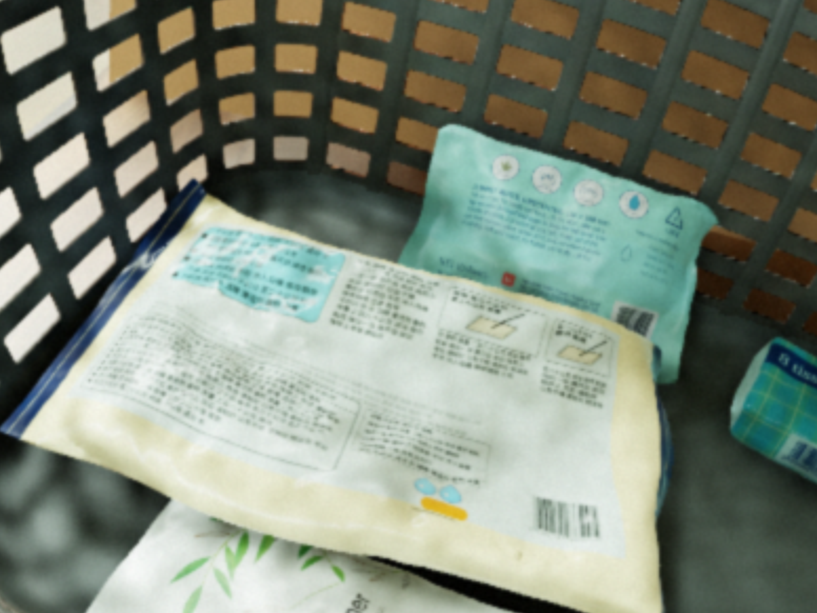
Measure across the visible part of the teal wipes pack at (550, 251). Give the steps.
Physical size ≈ 12.2 cm
Edges: (421, 211), (692, 296)
Size in the image = sqrt((692 - 421)^2 + (296 - 211)^2) = 284 px
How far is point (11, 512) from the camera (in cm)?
15.4
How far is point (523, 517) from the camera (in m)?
0.16
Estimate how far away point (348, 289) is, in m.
0.22
